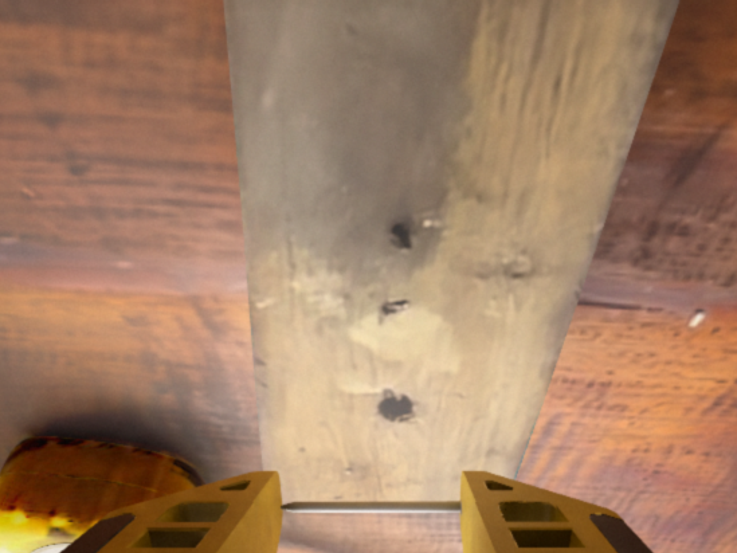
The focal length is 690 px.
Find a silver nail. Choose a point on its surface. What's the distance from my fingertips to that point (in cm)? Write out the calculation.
Where the fingertips would meet: at (370, 491), depth ≈ 15.7 cm
Silver nail: at (306, 508), depth ≈ 15.6 cm
Ahead = object depth - fingertip depth = 15.6 - 15.7 = -0.1 cm
Right of the fingertips ≈ -1.4 cm
Down from the fingertips ≈ 0.3 cm
Distance = √(ahead² + right² + down²) = √((-0.1)² + (-1.4)² + 0.3²) = 1.4 cm
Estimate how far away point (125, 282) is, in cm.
23.2
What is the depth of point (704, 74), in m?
0.186
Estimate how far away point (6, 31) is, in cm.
17.7
